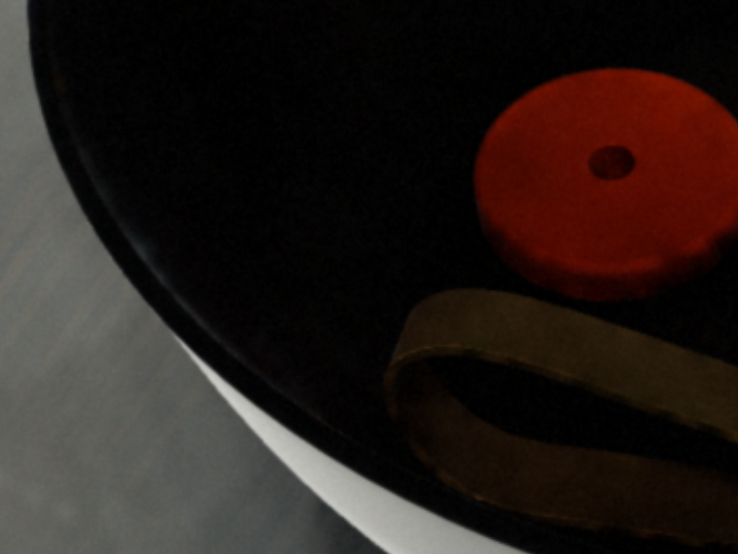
**Distance from camera to the spot at pixel (x=168, y=451): does it exceed 100 mm? True or false?**
true

**Tell me how far into the scene the spot at pixel (x=641, y=262) sits, measured from the camera.**
~196 mm

**Of the spot at pixel (x=121, y=15) and the spot at pixel (x=150, y=449), which sits deeper in the scene?**
the spot at pixel (x=150, y=449)

**I'd like the distance from the camera to the spot at pixel (x=658, y=310).**
~200 mm

